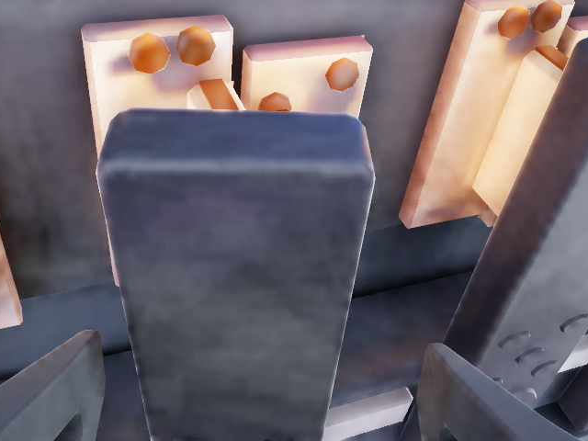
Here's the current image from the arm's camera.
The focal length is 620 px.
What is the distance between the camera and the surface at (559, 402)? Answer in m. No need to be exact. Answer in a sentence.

The surface at (559, 402) appears at a camera distance of 0.23 meters.

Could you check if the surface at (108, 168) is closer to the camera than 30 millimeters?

No.

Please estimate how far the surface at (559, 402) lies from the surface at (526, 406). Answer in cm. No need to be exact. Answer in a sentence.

The distance from the surface at (559, 402) to the surface at (526, 406) is 16 centimeters.

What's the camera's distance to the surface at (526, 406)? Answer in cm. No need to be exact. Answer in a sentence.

From the viewpoint of this photo, the surface at (526, 406) is 9 centimeters away.

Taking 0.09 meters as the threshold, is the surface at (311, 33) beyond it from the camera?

Yes.

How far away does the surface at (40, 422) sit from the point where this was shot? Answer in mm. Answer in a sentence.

Seen from the camera, the surface at (40, 422) lies at a depth of 83 millimeters.

